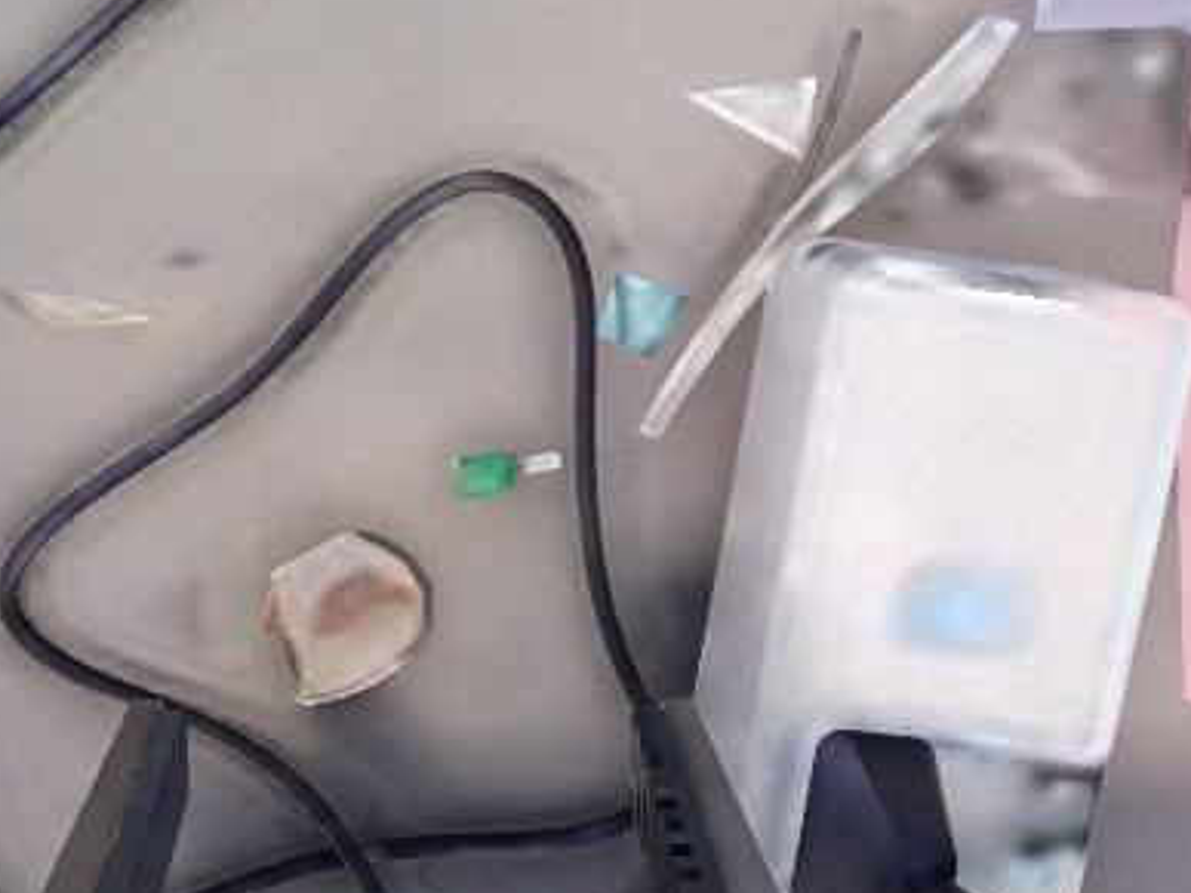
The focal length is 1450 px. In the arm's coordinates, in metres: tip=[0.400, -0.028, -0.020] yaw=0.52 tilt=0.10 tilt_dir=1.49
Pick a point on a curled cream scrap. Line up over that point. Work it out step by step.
Curled cream scrap: pixel (364, 629)
Spot straight below the gripper: (395, 602)
Offset right in the image ≈ -0.005 m
Offset up in the image ≈ -0.004 m
Image right, in the arm's axes = (cos(yaw), sin(yaw)) = (cos(0.52), sin(0.52)) = (0.868, 0.497)
Image up, in the arm's axes = (-sin(yaw), cos(yaw)) = (-0.497, 0.868)
Move = offset right × image right + offset up × image up = -0.005 × (0.868, 0.497) + (-0.004) × (-0.497, 0.868) = (-0.002, -0.006) m
Goal = tip + move = (0.400, -0.028) + (-0.002, -0.006) = (0.398, -0.034) m
Length of the move = √((-0.002)² + (-0.006)²) = 0.006 m
Lined up before the move (within 0.02 m)? 0.006 < 0.02, so yes
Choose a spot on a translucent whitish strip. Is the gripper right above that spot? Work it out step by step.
Translucent whitish strip: pixel (789, 226)
Spot straight below the gripper: (395, 602)
Offset right in the image ≈ 0.060 m
Offset up in the image ≈ 0.057 m
Image right, in the arm's axes = (cos(yaw), sin(yaw)) = (cos(0.52), sin(0.52)) = (0.868, 0.497)
Image up, in the arm's axes = (-sin(yaw), cos(yaw)) = (-0.497, 0.868)
Move = offset right × image right + offset up × image up = 0.060 × (0.868, 0.497) + 0.057 × (-0.497, 0.868) = (0.024, 0.079) m
Goal = tip + move = (0.400, -0.028) + (0.024, 0.079) = (0.424, 0.051) m
Length of the move = √(0.024² + 0.079²) = 0.083 m
Lined up (within 0.02 m)? 0.083 ≥ 0.02, so no
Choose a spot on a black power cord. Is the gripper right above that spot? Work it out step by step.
Black power cord: pixel (235, 392)
Spot straight below the gripper: (395, 602)
Offset right in the image ≈ -0.025 m
Offset up in the image ≈ 0.031 m
Image right, in the arm's axes = (cos(yaw), sin(yaw)) = (cos(0.52), sin(0.52)) = (0.868, 0.497)
Image up, in the arm's axes = (-sin(yaw), cos(yaw)) = (-0.497, 0.868)
Move = offset right × image right + offset up × image up = -0.025 × (0.868, 0.497) + 0.031 × (-0.497, 0.868) = (-0.037, 0.014) m
Goal = tip + move = (0.400, -0.028) + (-0.037, 0.014) = (0.363, -0.014) m
Length of the move = √((-0.037)² + 0.014²) = 0.040 m
Lined up (within 0.02 m)? 0.040 ≥ 0.02, so no
